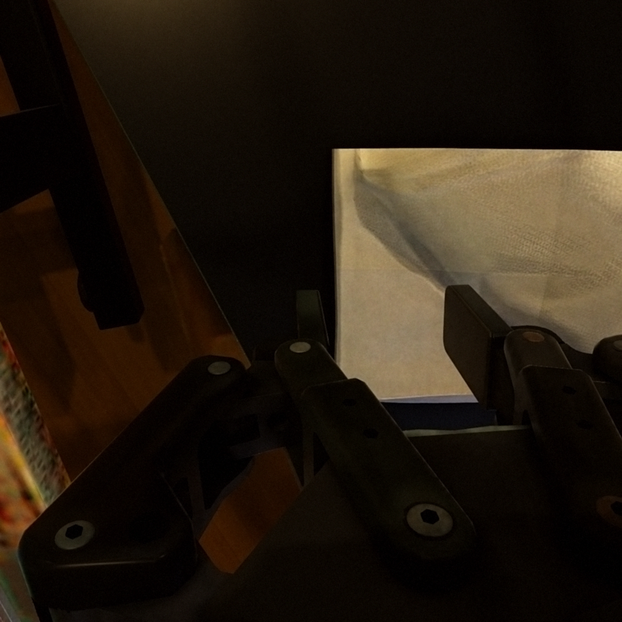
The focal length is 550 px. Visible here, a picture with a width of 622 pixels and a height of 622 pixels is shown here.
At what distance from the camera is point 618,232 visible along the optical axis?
0.213 m

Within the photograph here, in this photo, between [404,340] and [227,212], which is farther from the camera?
[404,340]

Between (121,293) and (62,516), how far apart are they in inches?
32.09

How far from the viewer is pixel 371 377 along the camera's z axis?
259 mm

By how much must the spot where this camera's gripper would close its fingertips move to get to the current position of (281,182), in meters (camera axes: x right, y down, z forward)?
(-0.034, -0.053, 0.052)

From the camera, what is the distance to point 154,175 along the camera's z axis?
0.718 feet

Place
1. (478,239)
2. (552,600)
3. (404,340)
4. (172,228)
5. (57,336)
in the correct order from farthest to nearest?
(57,336)
(172,228)
(404,340)
(478,239)
(552,600)

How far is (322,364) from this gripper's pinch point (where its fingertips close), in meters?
0.061

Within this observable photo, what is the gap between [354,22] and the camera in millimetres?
201

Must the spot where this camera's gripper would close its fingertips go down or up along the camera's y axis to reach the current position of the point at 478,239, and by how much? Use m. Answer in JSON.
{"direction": "up", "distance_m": 0.030}

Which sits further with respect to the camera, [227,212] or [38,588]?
[227,212]

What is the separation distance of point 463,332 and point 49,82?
0.749 m

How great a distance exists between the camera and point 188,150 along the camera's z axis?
0.707 ft

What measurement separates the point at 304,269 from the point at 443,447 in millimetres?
152

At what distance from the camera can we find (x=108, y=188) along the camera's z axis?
3.084 feet

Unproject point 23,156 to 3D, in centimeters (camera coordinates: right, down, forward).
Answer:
(-32.9, -17.7, 62.5)

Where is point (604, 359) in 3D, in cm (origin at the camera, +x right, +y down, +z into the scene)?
(6.4, 1.1, 12.0)

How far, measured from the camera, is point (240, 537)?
4.238 feet

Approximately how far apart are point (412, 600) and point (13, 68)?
0.832 meters

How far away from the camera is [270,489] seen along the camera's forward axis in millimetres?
1238

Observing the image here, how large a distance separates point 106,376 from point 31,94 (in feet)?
1.830

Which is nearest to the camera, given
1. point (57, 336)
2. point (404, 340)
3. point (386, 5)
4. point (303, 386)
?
point (303, 386)

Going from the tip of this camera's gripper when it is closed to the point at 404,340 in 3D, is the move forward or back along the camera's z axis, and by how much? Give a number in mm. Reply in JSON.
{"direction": "forward", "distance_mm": 77}

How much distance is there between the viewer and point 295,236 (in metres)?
0.233

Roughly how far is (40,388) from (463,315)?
111.2cm

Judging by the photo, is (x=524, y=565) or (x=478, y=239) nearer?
(x=524, y=565)

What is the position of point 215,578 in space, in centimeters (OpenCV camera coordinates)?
(-1.4, 3.8, 7.8)
